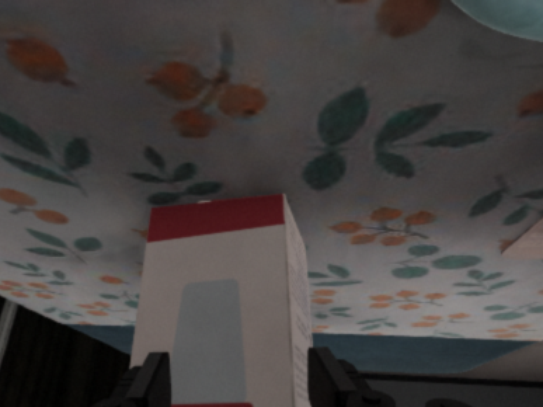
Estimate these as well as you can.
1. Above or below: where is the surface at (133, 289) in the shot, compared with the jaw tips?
above
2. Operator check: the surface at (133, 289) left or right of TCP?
left
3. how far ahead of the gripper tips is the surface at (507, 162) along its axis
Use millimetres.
73 millimetres
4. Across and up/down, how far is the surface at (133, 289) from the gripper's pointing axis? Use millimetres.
111 millimetres to the left and 38 millimetres down
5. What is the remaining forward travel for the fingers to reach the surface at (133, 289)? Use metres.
0.303 metres
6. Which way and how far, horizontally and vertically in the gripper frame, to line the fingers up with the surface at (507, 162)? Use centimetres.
14.2 centimetres to the right and 8.4 centimetres up
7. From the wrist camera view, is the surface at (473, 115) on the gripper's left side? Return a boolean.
false
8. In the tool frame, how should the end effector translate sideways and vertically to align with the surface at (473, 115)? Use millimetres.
107 millimetres to the right and 102 millimetres up
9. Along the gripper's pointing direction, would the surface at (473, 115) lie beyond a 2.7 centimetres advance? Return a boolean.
true
